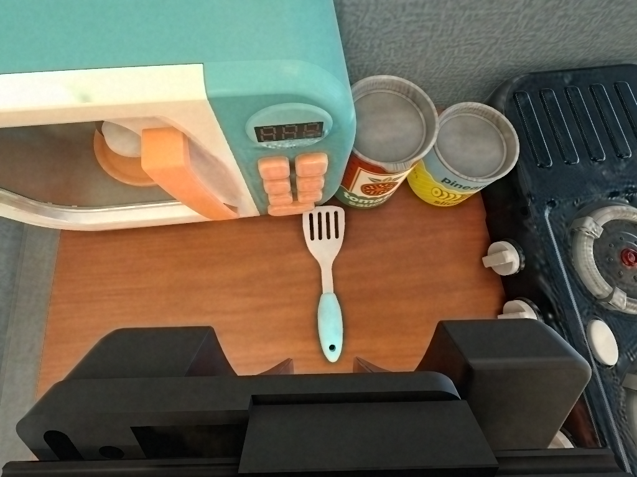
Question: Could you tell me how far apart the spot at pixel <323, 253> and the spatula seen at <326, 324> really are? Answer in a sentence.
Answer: The straight-line distance between the spot at pixel <323, 253> and the spatula seen at <326, 324> is 2 inches.

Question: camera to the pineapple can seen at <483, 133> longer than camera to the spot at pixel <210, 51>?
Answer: Yep

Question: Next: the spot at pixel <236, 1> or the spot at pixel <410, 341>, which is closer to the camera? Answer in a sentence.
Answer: Out of the spot at pixel <236, 1> and the spot at pixel <410, 341>, closest to the camera is the spot at pixel <236, 1>.

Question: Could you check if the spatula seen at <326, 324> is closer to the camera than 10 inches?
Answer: Yep

